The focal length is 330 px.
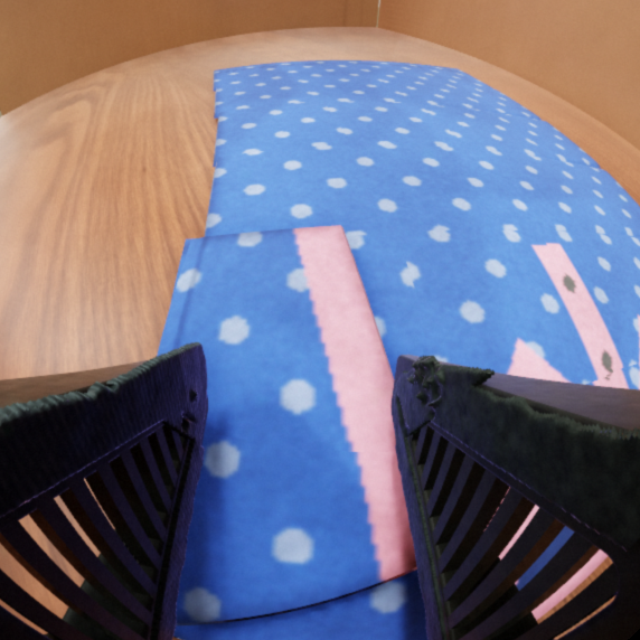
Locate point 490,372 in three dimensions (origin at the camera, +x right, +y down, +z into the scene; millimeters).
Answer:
(18, 6, 33)

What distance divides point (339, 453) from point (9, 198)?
0.825 ft

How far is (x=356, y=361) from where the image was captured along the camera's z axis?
0.085 m

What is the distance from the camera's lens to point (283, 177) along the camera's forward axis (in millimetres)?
136

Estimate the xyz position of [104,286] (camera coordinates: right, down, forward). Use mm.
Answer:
(-81, -11, 106)

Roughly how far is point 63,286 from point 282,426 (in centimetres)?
10.6

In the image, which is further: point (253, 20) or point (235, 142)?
point (253, 20)

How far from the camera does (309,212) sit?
0.402 ft

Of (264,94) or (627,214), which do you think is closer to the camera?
(627,214)

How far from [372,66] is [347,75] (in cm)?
5.5

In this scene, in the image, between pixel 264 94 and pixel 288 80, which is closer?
pixel 264 94

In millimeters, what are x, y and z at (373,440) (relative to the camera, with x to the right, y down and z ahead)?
(12, 28, 74)

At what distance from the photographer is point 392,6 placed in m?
0.454

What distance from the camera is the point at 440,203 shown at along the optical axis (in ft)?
0.426

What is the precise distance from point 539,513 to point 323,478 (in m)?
0.053

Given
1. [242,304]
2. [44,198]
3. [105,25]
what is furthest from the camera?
[105,25]

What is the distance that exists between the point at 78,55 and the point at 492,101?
0.610m

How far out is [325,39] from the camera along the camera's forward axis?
1.244 feet

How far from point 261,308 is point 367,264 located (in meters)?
0.039

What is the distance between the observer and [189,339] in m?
0.086

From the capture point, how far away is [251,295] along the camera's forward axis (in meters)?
0.094

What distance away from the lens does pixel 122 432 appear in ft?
0.107

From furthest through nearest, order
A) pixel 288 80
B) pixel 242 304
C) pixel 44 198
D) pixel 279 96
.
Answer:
1. pixel 288 80
2. pixel 279 96
3. pixel 44 198
4. pixel 242 304
